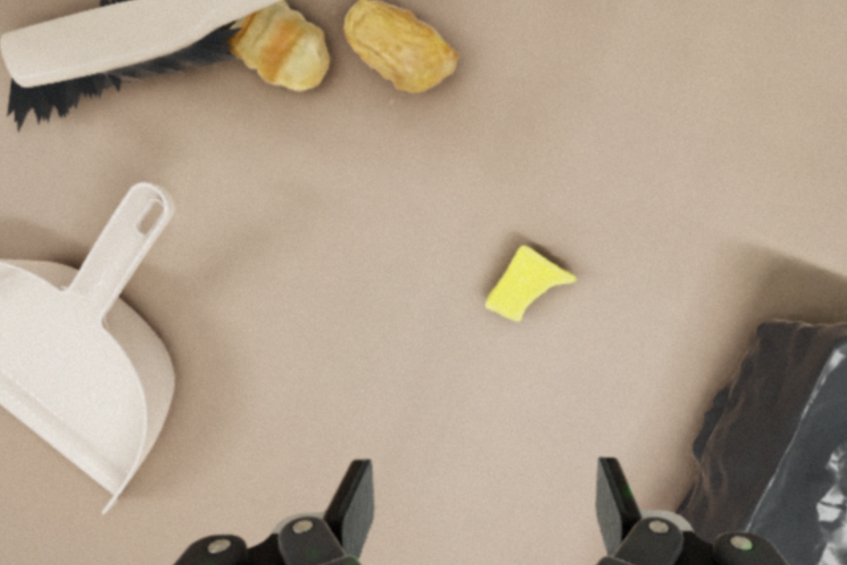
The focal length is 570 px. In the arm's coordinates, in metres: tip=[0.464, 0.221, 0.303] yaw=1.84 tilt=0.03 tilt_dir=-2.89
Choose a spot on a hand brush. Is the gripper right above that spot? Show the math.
Hand brush: pixel (48, 78)
Spot straight below the gripper: (491, 309)
Gap right in the picture ~ -0.315 m
Gap up in the picture ~ 0.174 m
Picture right, in the arm's axes = (cos(yaw), sin(yaw)) = (cos(1.84), sin(1.84)) = (-0.266, 0.964)
Picture up, in the arm's axes = (-sin(yaw), cos(yaw)) = (-0.964, -0.266)
Move = gap right * picture right + gap up * picture up = -0.315 * (-0.266, 0.964) + 0.174 * (-0.964, -0.266) = (-0.084, -0.350) m
Goal = tip + move = (0.464, 0.221) + (-0.084, -0.350) = (0.380, -0.129) m
Length of the move = sqrt((-0.084)**2 + (-0.350)**2) = 0.360 m
Lined up (within 0.02 m)? 0.360 >= 0.02, so no
